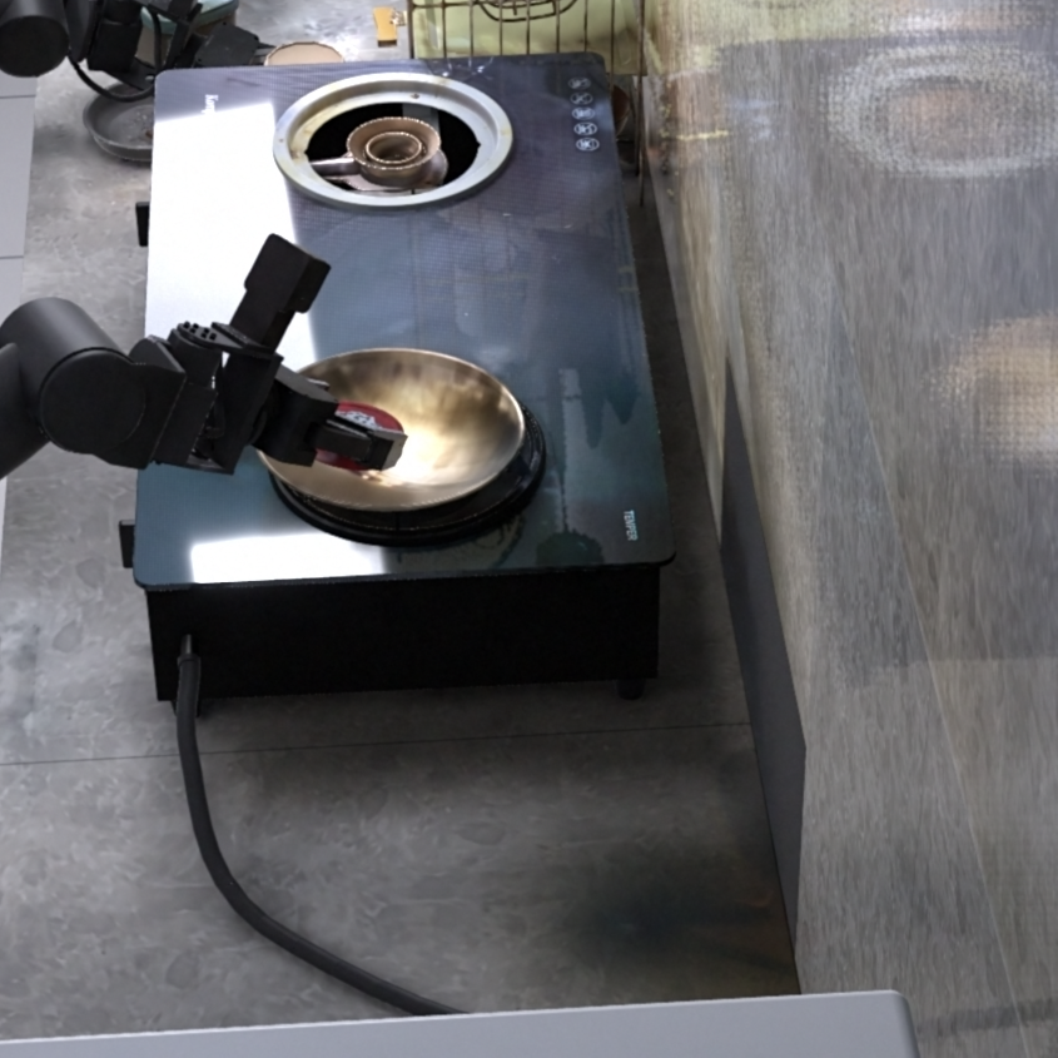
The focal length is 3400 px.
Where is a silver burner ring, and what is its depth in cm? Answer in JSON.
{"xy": [493, 133], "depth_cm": 300.9}
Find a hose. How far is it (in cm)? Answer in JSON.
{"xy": [322, 962], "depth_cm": 243.5}
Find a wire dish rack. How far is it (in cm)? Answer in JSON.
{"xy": [386, 24], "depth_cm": 321.0}
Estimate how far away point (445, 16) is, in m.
3.12
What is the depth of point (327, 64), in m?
3.10
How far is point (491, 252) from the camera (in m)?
2.86
